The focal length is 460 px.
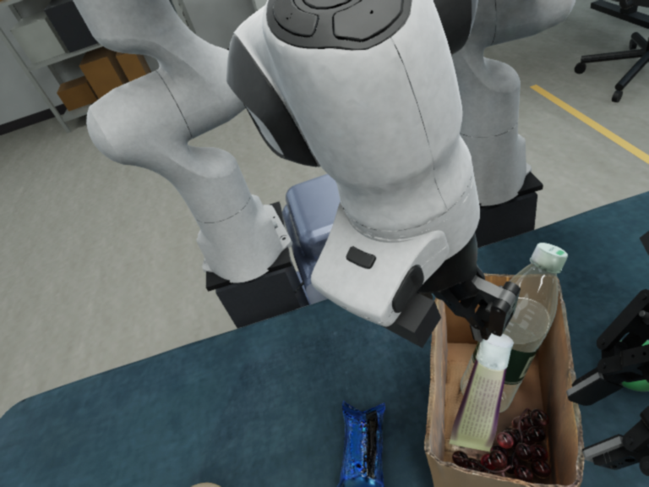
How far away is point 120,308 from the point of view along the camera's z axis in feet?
6.682

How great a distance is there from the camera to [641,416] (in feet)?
1.009

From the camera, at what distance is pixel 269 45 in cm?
21.4

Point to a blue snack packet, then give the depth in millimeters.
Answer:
(368, 461), 553 millimeters

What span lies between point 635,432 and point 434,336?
214 millimetres

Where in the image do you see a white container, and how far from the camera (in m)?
[472, 410], 0.533 m

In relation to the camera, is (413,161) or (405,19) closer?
(405,19)

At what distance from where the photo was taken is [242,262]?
2.798 feet

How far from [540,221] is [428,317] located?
1721 mm

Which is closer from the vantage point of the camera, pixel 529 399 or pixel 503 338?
pixel 503 338

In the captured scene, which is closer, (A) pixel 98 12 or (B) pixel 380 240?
(B) pixel 380 240

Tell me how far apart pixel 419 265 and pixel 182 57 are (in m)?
0.502

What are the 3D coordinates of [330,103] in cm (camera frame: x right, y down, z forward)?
(0.3, -6.4, 20.9)

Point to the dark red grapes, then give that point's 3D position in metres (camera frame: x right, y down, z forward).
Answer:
(528, 425), at (0.245, 0.219, 0.550)

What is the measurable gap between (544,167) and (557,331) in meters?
1.749

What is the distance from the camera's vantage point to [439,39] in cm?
21.0

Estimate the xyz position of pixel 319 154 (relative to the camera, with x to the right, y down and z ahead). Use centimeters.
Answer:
(-0.3, -4.8, 24.9)

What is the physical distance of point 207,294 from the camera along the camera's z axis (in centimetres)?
196.8

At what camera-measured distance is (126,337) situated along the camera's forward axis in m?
1.897

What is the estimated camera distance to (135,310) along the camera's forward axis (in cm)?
200.1
